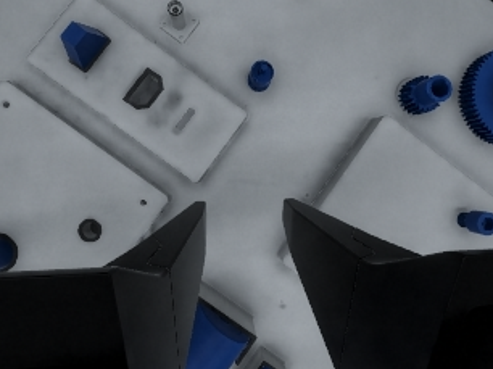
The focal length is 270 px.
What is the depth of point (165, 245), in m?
0.07
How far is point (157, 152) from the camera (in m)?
0.15
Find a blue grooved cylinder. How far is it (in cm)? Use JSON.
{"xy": [256, 82], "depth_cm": 15.3}
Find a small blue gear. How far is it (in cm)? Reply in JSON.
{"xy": [416, 91], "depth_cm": 16.1}
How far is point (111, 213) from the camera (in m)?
0.15
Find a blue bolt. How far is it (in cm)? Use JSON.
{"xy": [471, 219], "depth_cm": 14.9}
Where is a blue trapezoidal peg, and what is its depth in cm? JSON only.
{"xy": [86, 44], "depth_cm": 13.9}
